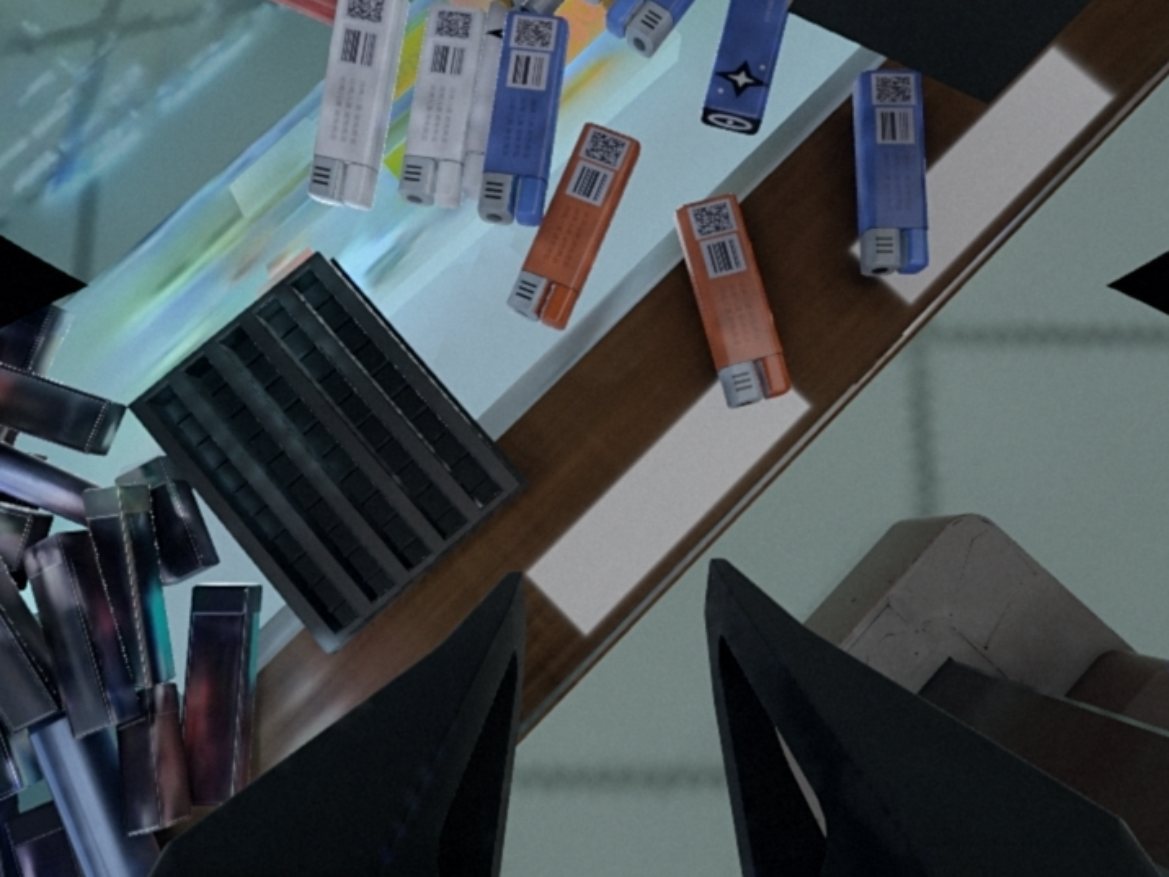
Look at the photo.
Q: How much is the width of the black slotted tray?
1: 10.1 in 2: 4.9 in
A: 2
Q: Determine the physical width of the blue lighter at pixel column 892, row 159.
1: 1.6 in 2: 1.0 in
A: 2
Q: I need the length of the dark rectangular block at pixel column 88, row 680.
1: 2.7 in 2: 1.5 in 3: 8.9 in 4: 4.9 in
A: 1
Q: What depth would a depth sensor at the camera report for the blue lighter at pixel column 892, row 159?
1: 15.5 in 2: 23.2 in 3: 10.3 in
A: 3
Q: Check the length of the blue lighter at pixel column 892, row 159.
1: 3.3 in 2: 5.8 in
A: 1
